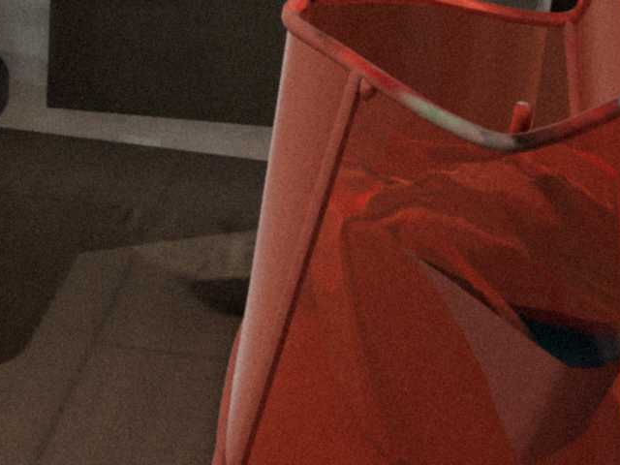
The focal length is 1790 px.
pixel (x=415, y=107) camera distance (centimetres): 109.0
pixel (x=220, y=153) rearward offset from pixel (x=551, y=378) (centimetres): 69.4
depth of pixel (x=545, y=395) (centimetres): 113.9
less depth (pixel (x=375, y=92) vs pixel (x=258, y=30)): pixel (x=375, y=92)
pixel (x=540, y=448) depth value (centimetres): 117.6
